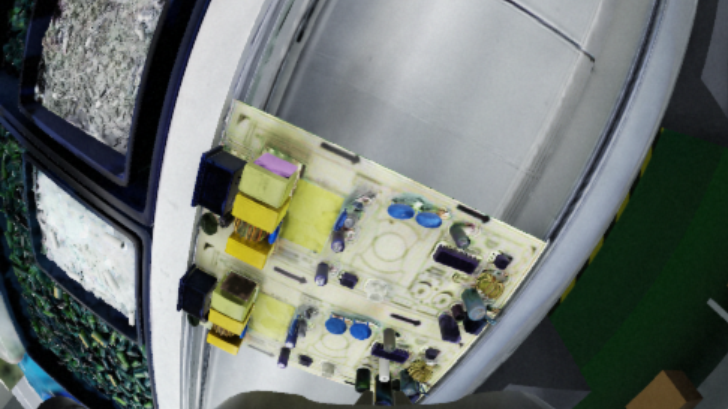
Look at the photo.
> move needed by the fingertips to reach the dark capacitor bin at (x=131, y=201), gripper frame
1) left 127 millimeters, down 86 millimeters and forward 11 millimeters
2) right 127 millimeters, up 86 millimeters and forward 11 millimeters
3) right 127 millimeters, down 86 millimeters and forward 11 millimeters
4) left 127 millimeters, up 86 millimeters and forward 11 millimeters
4
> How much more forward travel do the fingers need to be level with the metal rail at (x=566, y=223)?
8 millimeters.
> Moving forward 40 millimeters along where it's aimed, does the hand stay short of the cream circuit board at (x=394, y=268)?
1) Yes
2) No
2
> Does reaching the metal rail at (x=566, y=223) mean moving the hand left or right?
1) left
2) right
2
